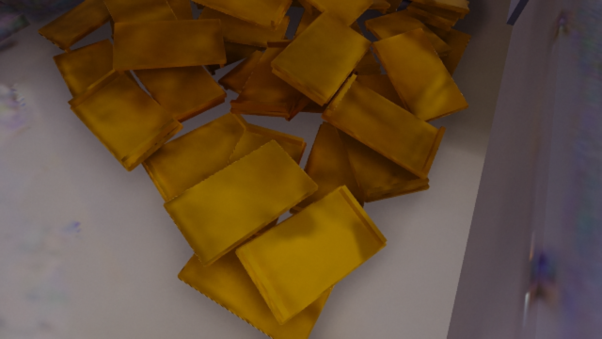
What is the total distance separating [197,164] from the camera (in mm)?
117

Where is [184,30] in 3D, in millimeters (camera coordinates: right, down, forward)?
(-43, -51, 131)

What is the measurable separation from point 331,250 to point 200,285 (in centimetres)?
3.6

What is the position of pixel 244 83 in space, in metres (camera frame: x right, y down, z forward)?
(-0.021, -0.032, 0.130)

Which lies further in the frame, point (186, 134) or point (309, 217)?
point (186, 134)

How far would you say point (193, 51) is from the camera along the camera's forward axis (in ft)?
0.415

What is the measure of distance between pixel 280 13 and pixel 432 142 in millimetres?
84

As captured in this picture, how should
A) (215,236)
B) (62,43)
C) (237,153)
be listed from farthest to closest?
(62,43)
(237,153)
(215,236)

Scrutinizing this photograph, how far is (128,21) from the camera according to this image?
13.5 cm

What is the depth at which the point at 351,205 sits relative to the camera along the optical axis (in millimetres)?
105

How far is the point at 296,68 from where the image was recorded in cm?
11.3

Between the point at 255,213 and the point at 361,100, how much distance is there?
0.053 m

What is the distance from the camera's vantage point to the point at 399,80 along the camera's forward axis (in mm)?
131

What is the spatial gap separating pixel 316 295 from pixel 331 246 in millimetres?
14

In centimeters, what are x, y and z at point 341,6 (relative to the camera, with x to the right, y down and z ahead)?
(1.6, -6.6, 14.2)

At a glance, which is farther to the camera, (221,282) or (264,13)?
(264,13)

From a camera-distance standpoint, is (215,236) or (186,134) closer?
(215,236)

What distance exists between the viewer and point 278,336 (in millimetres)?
88

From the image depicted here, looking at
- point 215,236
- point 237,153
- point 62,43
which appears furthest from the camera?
point 62,43

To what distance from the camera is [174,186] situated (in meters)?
0.112

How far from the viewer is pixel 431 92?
0.427 feet

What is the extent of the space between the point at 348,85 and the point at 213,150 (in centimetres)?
5.0

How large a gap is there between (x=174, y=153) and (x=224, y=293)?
0.168 ft
